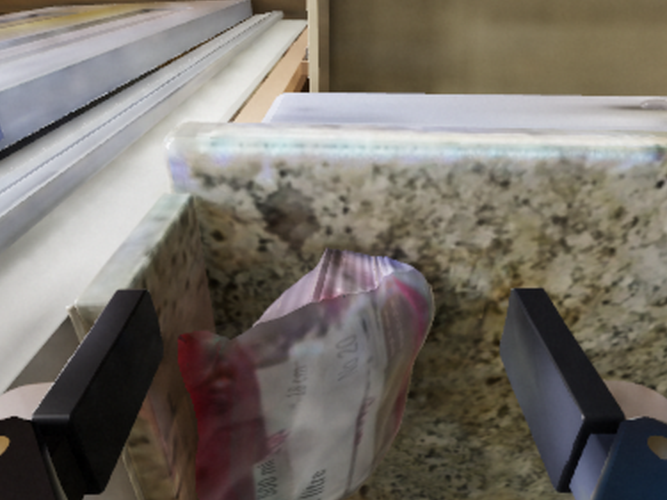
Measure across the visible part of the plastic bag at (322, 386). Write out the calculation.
True size ≈ 15.0 cm
Edges: (195, 462), (431, 322)
Size in pixels = √((431 − 195)² + (462 − 322)²) = 274 px
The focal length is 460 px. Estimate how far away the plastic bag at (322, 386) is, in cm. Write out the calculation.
Distance = focal length × true size ÷ size in pixels = 460 × 15.0 ÷ 274 = 25.2 cm
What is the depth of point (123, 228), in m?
0.24
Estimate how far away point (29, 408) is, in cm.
8.1
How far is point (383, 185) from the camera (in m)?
0.26
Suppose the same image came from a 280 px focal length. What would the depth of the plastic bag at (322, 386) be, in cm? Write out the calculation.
Distance = focal length × true size ÷ size in pixels = 280 × 15.0 ÷ 274 = 15.3 cm
